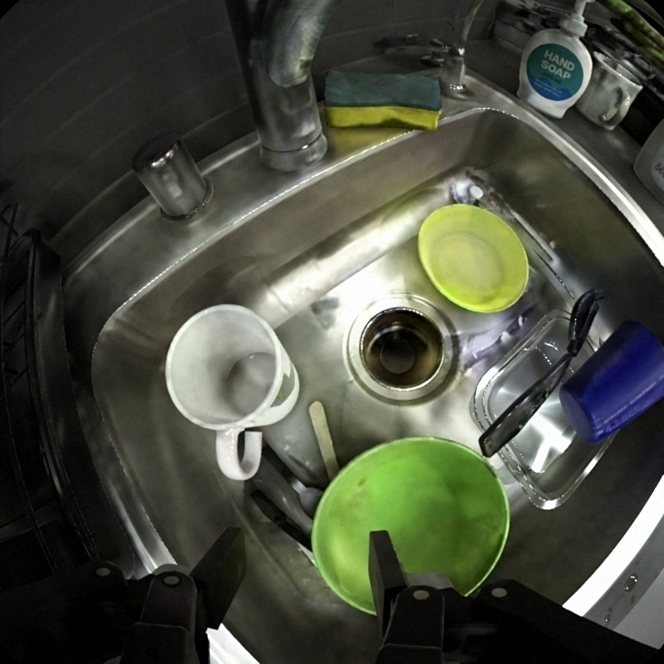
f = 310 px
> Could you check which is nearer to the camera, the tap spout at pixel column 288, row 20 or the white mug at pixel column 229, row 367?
tap spout
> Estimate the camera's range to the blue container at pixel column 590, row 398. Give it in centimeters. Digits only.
18.4
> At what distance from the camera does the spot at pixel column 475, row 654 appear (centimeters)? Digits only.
4.1
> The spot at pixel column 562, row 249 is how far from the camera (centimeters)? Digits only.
30.3
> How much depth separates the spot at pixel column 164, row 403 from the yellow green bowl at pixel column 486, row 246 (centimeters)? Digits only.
4.8
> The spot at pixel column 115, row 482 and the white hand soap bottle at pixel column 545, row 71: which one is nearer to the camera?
spot at pixel column 115, row 482
